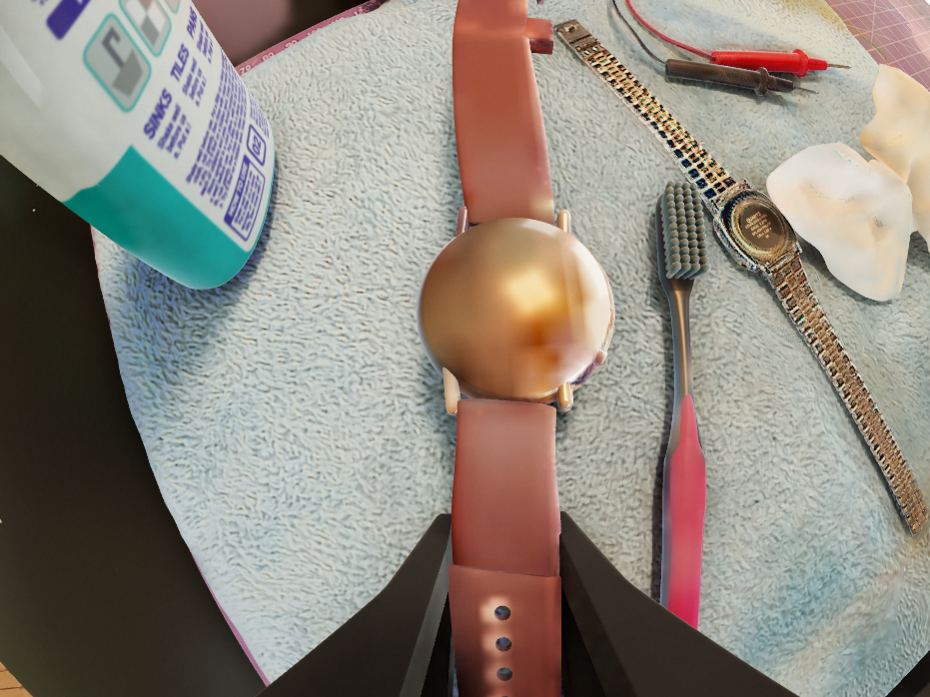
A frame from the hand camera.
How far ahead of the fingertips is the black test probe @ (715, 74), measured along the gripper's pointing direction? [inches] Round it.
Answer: 4in or so.
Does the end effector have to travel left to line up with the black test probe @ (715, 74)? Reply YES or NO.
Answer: NO
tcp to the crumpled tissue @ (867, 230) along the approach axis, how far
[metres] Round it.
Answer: About 0.04m along the axis.
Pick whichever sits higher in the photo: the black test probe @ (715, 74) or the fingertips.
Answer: The black test probe @ (715, 74) is higher in the photo.
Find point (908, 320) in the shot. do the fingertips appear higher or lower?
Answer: The fingertips are lower in the shot.
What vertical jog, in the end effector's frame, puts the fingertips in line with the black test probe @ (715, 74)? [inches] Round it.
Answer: The up/down move of the end effector in its own frame that lines it up with the black test probe @ (715, 74) is 4in up.
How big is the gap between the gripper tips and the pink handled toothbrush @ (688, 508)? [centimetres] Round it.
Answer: It's 5cm.
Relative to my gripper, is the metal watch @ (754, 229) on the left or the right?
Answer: Right, I think.
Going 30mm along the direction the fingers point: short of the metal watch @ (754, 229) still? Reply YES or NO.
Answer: YES
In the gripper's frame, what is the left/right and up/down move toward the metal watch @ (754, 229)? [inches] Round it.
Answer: The gripper should go 3in to the right and 2in up.
